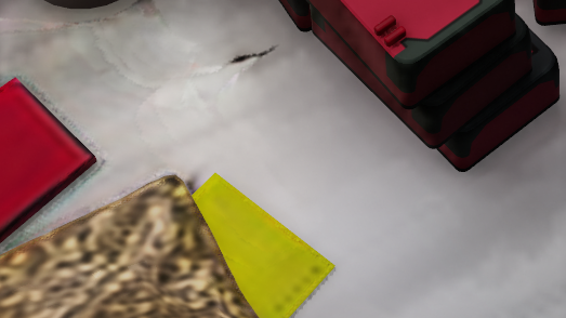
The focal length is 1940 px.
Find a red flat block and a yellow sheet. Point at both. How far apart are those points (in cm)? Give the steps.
Red flat block: pixel (13, 133), depth ≈ 111.5 cm
Yellow sheet: pixel (280, 286), depth ≈ 105.6 cm
Offset in the image plane ≈ 17.2 cm
Depth offset = 111.5 - 105.6 = 5.9 cm
Total distance = √(offset in the image plane² + depth offset²) = √(17.2² + 5.9²) = 18.2 cm
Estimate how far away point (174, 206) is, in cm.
108.1
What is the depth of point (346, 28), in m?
0.99
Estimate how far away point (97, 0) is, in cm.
113.8
